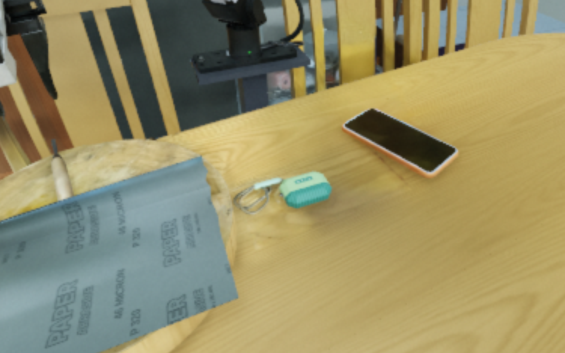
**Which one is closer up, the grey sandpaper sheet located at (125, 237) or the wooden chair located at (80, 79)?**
grey sandpaper sheet

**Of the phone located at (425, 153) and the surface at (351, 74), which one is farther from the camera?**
surface at (351, 74)

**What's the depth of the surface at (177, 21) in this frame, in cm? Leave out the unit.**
140.4

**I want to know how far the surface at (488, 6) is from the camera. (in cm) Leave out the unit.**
106.0

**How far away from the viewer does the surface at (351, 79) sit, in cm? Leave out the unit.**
103.3

